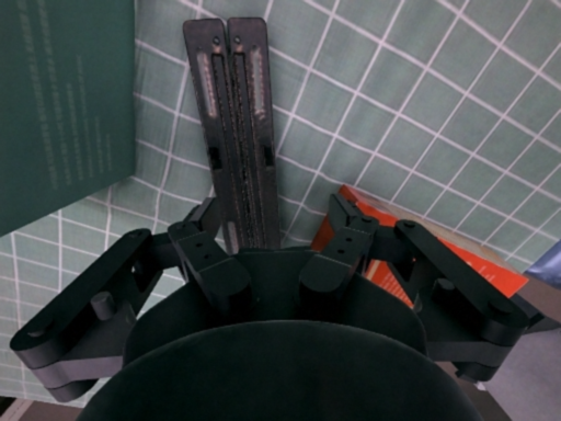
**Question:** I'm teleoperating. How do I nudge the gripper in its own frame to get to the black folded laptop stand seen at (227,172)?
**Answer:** 43 mm to the left, 10 mm up, 56 mm forward

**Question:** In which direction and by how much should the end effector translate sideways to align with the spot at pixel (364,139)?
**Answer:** 87 mm to the right

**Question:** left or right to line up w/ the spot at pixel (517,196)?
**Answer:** Right

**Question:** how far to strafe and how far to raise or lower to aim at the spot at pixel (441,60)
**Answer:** 141 mm to the right, 100 mm up

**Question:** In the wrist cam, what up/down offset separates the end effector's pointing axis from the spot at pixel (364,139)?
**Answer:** 37 mm up

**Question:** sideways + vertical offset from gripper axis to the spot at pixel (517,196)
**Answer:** 270 mm to the right, 25 mm down

